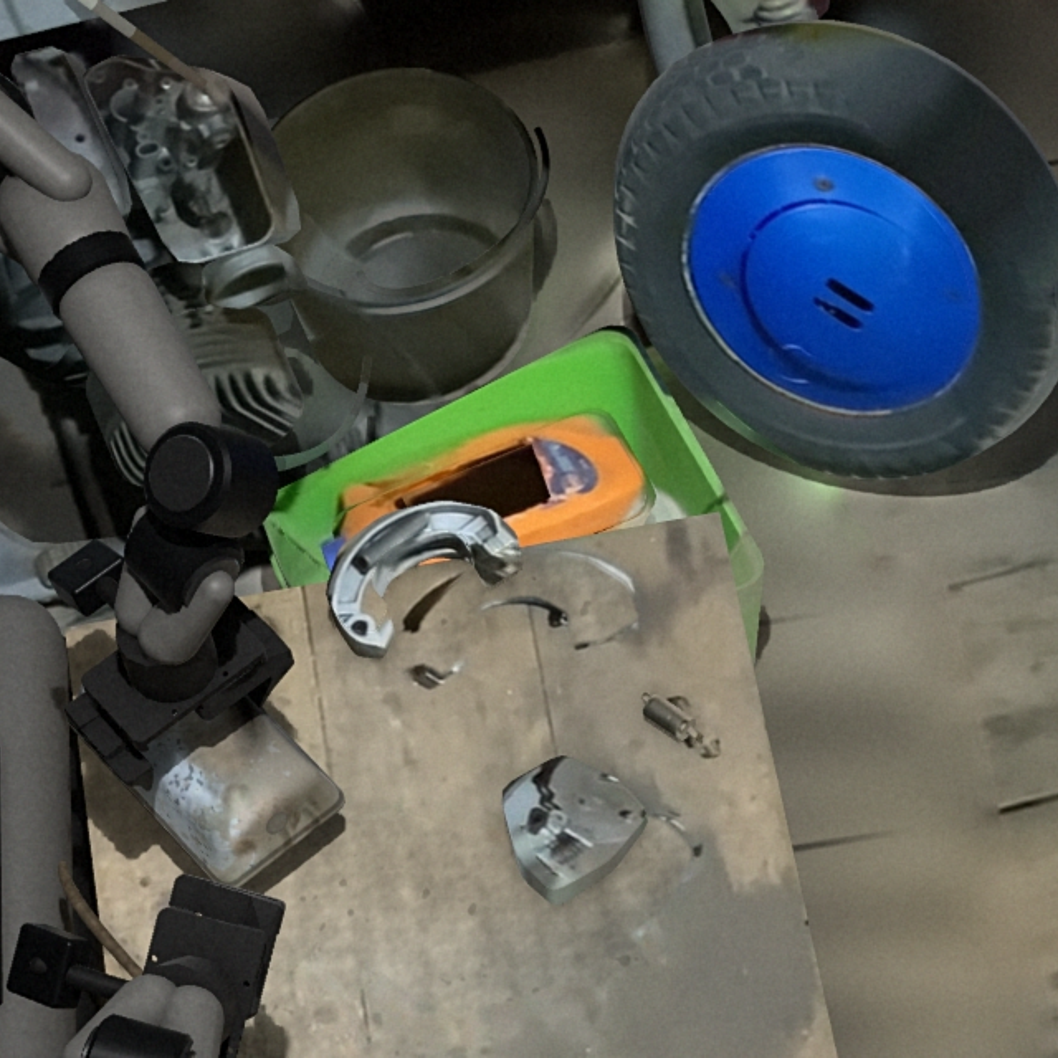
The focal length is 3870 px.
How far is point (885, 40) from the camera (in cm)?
266.6
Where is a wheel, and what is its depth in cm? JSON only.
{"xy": [843, 300], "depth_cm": 277.3}
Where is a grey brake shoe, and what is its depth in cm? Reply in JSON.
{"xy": [407, 549], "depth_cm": 263.8}
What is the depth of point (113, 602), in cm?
243.8
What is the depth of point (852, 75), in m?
2.65
